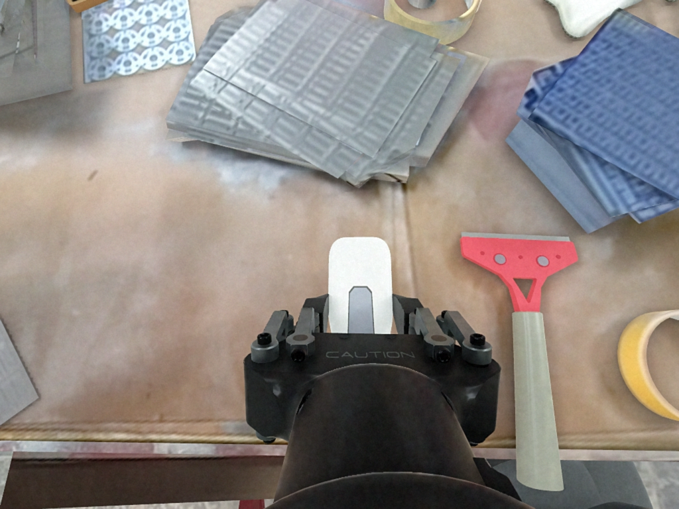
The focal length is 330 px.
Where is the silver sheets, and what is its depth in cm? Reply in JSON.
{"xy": [301, 71], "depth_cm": 31.8}
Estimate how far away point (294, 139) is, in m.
0.302
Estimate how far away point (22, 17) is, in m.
0.319
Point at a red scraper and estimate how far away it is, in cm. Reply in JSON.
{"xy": [532, 454], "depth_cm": 24.3}
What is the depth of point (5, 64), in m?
0.293
